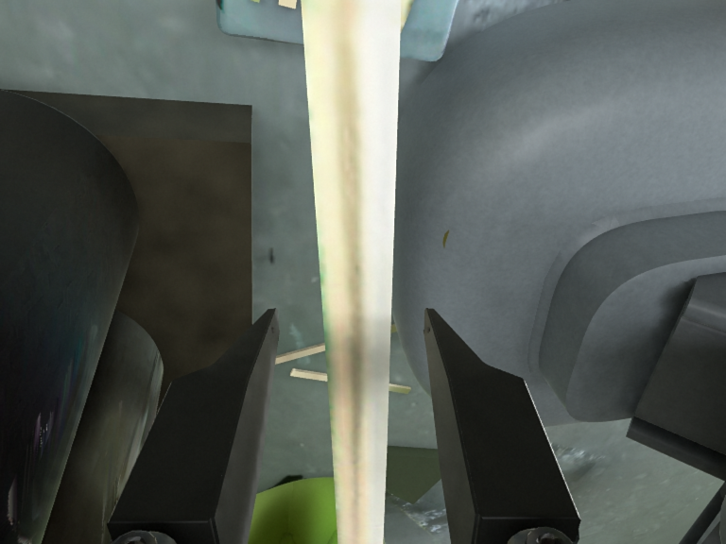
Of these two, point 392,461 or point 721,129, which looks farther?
point 392,461

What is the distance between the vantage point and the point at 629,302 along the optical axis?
0.483 meters

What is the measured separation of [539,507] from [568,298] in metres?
0.500

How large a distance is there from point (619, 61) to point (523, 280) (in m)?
0.219

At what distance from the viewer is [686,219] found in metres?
0.509

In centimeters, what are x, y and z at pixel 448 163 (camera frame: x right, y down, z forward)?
(8.1, -10.3, 49.9)

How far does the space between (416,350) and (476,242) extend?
0.597 ft

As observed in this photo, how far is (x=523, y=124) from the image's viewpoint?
463mm

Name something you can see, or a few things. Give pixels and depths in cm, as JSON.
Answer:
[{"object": "pale wooden slat", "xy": [357, 128], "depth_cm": 8.6}]

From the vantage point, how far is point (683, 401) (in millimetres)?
521

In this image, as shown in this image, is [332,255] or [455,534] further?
[332,255]

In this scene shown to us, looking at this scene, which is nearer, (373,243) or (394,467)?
(373,243)

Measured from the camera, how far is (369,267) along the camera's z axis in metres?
0.103

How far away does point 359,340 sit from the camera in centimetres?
11.5

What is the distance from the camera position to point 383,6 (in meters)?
0.076

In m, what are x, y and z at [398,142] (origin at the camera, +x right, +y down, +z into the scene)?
(0.042, -0.153, 0.617)

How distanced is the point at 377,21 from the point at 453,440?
6.3 cm

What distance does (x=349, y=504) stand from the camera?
15.4cm
